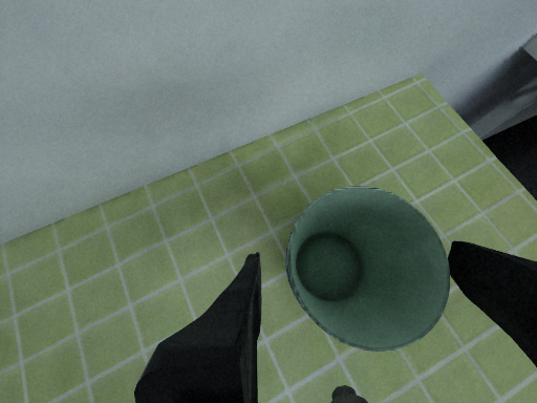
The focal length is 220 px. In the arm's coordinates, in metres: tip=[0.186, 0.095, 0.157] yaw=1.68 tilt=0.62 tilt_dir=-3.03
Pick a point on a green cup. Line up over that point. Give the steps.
Green cup: at (352, 277)
Spot straight below the gripper: (328, 266)
Error right in the picture ~ 0.018 m
Error up in the picture ~ -0.010 m
Picture right, in the arm's axes = (cos(yaw), sin(yaw)) = (cos(1.68), sin(1.68)) = (-0.109, 0.994)
Picture up, in the arm's axes = (-sin(yaw), cos(yaw)) = (-0.994, -0.109)
Move = error right * picture right + error up * picture up = 0.018 * (-0.109, 0.994) + (-0.010) * (-0.994, -0.109) = (0.008, 0.019) m
New position = tip + move = (0.186, 0.095) + (0.008, 0.019) = (0.194, 0.114) m
Distance to move = sqrt(0.008**2 + 0.019**2) = 0.021 m
Lined up to begin with (within 0.02 m)? 0.021 >= 0.02, so no
